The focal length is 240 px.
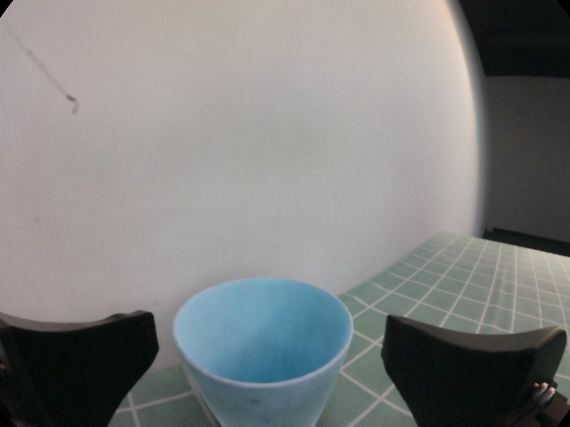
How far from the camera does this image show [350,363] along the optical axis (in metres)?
0.150

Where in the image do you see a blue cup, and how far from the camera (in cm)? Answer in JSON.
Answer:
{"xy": [278, 352], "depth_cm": 13.0}

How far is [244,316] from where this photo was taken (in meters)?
0.126

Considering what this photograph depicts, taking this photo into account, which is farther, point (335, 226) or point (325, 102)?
point (335, 226)

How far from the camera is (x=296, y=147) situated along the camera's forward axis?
189 mm

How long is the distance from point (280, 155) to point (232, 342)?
13.6 cm

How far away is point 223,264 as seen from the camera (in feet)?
0.533

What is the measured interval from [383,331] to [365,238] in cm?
12.0

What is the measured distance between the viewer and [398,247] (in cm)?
35.1

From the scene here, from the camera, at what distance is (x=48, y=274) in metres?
0.086

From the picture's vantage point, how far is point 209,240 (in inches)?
6.04

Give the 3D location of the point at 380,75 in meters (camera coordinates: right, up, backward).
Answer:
(0.127, 0.183, -0.262)

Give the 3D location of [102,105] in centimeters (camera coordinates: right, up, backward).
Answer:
(-10.2, 6.0, -9.6)

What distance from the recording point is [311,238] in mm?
216

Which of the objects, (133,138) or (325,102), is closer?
(133,138)

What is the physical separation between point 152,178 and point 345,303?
8.48 inches

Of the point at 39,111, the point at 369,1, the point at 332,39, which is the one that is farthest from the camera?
the point at 369,1
